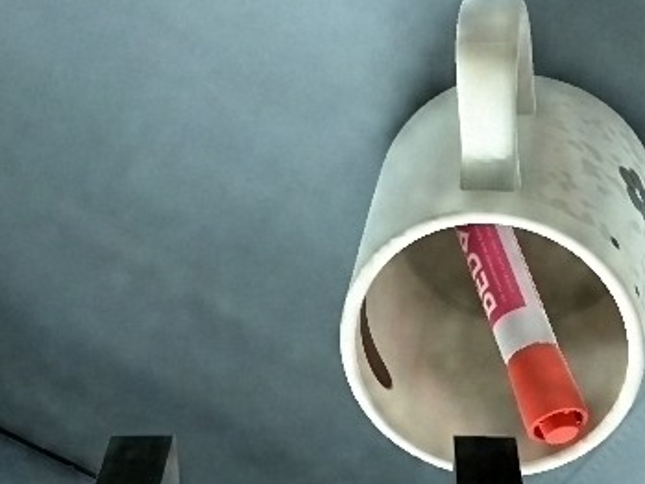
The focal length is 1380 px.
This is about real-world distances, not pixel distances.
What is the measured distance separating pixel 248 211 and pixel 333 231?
32 millimetres

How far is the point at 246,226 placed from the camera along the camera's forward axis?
50.2 cm

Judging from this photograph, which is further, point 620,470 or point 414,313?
point 620,470

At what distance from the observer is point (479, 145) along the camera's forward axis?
0.377m

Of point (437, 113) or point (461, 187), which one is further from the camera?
point (437, 113)

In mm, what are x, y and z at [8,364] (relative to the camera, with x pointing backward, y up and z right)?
(-547, -48, -123)

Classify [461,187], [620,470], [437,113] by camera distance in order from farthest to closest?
[620,470] → [437,113] → [461,187]

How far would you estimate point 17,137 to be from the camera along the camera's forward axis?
495 mm

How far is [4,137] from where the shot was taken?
1.625 feet

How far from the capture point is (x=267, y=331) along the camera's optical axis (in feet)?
1.706

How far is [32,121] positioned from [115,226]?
1.91 inches

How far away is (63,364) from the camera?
0.542 m

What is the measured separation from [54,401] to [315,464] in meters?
0.107

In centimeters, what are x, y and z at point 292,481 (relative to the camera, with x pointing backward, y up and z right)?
(-55.4, -9.6, -1.2)

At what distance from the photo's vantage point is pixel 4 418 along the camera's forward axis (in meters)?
0.565

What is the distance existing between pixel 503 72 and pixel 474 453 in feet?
0.747

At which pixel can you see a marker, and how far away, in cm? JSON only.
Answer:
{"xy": [505, 281], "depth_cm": 41.8}

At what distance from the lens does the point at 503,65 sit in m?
0.371
